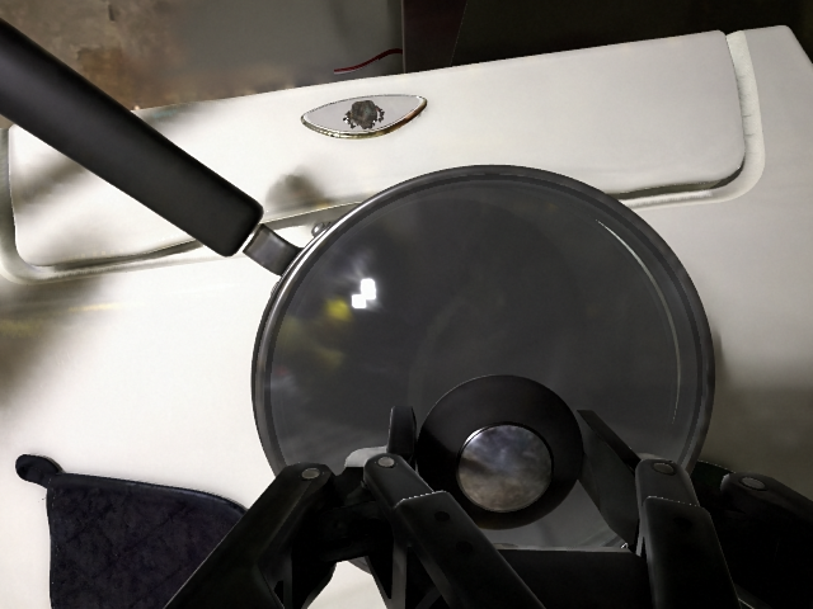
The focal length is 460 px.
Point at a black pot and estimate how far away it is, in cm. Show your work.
Location: (42, 93)
Edge pixels: (92, 172), (134, 114)
Size in pixels = sqrt((134 - 92)**2 + (172 - 114)**2) = 72 px
Physical size ~ 2.7 cm
Depth = focal length * physical size / size in pixels = 460 * 2.7 / 72 = 17.2 cm
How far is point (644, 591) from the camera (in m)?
0.081
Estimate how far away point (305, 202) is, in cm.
31.5
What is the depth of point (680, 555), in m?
0.080
